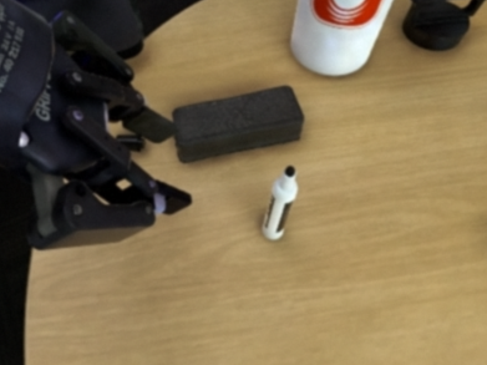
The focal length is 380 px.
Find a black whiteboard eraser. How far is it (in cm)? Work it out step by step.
Location: (219, 125)
Endpoints: (232, 97), (243, 150)
Size in pixels = sqrt((243 - 232)^2 + (150 - 97)^2) = 54 px
Actual size: about 5.4 cm
Distance from the camera = focal length * actual size / size in pixels = 380 * 5.4 / 54 = 38.0 cm
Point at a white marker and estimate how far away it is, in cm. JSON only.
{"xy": [274, 216], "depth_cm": 29.4}
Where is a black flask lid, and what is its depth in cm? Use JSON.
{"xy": [432, 18], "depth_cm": 43.9}
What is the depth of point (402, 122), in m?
0.398
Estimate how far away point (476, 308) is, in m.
0.306
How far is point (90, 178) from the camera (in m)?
0.207
